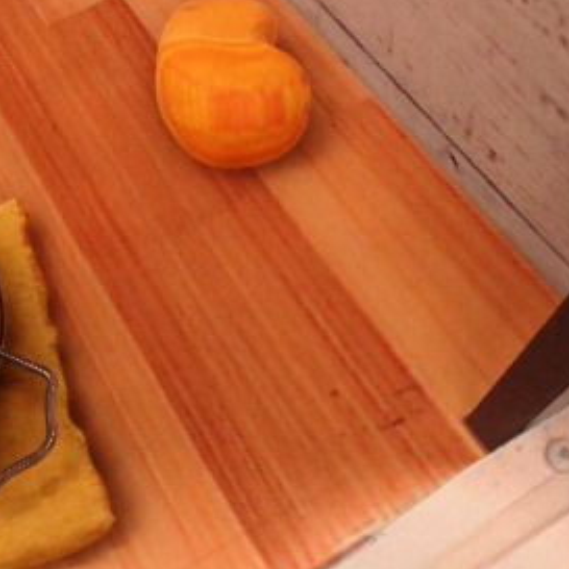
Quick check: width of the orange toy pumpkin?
1.7 in
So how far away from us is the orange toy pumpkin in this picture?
9.3 in
